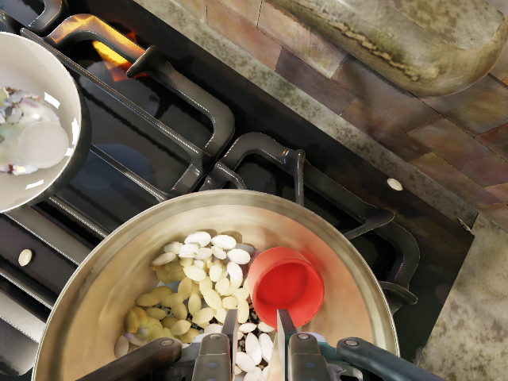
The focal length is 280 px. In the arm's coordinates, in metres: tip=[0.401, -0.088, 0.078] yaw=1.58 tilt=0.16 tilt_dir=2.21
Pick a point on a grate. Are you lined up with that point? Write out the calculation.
Grate: pixel (85, 25)
Spot straight below the gripper: (246, 304)
Offset right in the picture ≈ -0.165 m
Offset up in the picture ≈ 0.268 m
Picture right, in the arm's axes = (cos(yaw), sin(yaw)) = (cos(1.58), sin(1.58)) = (-0.009, 1.000)
Picture up, in the arm's axes = (-sin(yaw), cos(yaw)) = (-1.000, -0.009)
Move = offset right × picture right + offset up × picture up = -0.165 × (-0.009, 1.000) + 0.268 × (-1.000, -0.009) = (-0.267, -0.167) m
Goal = tip + move = (0.401, -0.088) + (-0.267, -0.167) = (0.134, -0.255) m
Distance to move = √((-0.267)² + (-0.167)²) = 0.315 m
Lined up (within 0.02 m)? 0.315 ≥ 0.02, so no
